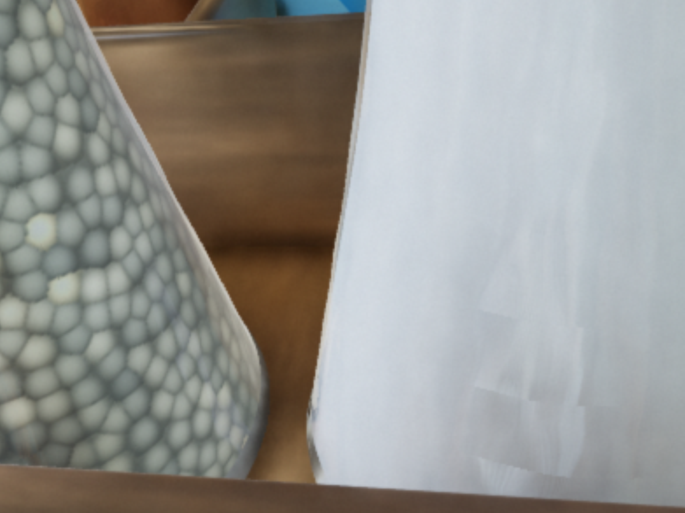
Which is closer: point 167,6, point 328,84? Point 328,84.
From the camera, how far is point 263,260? 16.2 cm.
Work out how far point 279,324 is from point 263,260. 2.0 cm.
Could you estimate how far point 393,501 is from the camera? 6.4 cm.
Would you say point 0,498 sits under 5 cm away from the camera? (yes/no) No.
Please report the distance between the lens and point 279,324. 14.7 cm.
